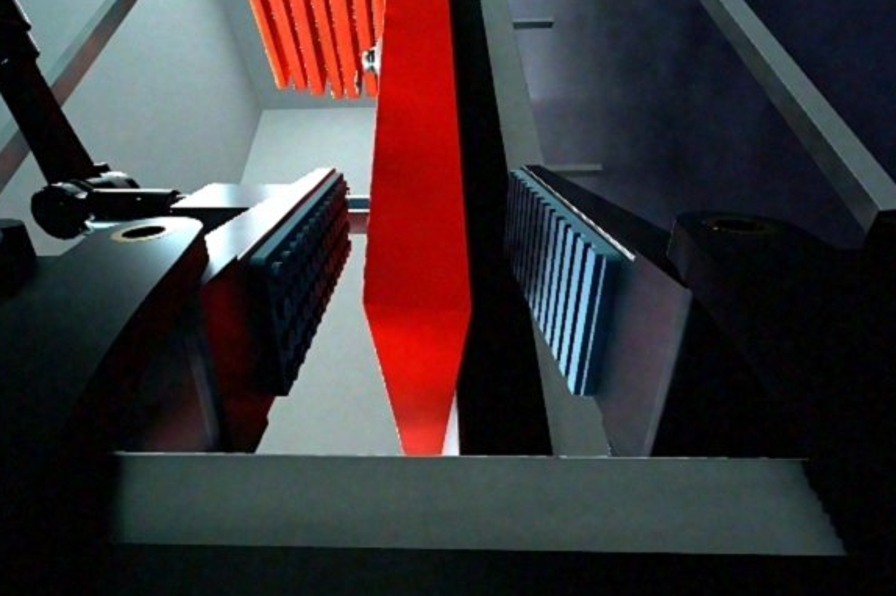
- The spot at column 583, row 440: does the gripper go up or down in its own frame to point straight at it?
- down
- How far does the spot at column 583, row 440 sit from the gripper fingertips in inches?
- 5 inches
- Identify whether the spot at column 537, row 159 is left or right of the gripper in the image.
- right
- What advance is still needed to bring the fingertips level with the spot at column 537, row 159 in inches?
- 7 inches
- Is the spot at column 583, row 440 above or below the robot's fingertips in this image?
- below
